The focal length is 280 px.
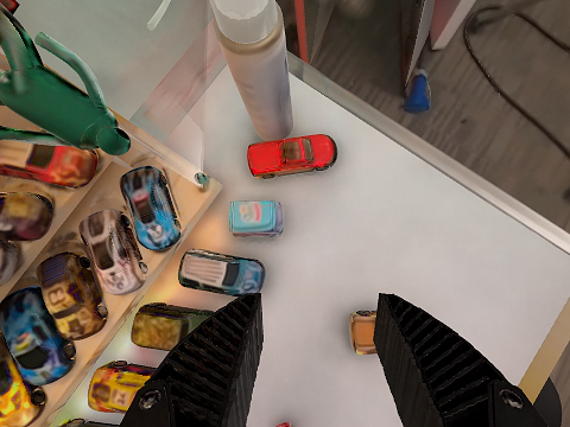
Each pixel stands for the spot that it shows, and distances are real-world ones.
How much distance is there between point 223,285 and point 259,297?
0.325 ft

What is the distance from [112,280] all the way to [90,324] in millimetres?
34

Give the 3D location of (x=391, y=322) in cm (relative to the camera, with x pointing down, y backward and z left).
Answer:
(4.0, -9.9, -3.9)

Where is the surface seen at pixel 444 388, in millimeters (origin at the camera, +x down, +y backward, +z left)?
(49, -75, -45)

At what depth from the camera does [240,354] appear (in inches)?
3.47

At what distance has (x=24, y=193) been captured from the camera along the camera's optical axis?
0.591ft

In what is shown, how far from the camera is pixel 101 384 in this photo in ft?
0.682

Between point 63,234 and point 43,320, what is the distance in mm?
64

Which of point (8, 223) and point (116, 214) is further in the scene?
point (116, 214)

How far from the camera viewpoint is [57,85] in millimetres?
82

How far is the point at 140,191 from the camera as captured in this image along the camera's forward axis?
0.209m

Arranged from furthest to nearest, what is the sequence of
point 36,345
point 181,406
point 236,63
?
point 36,345 > point 236,63 > point 181,406

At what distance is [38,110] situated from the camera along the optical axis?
0.081 m

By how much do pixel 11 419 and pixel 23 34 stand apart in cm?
25.6

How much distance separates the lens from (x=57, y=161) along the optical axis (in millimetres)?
178

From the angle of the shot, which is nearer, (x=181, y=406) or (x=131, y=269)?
(x=181, y=406)

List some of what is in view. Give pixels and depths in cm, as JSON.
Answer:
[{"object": "red toy car", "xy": [279, 161], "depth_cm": 22.0}, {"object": "spray bottle", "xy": [245, 64], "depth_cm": 14.1}, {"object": "brown toy car", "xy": [82, 298], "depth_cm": 20.7}, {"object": "blue toy car", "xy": [51, 355], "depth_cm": 20.4}]

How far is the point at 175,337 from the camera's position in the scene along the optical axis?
0.204 m
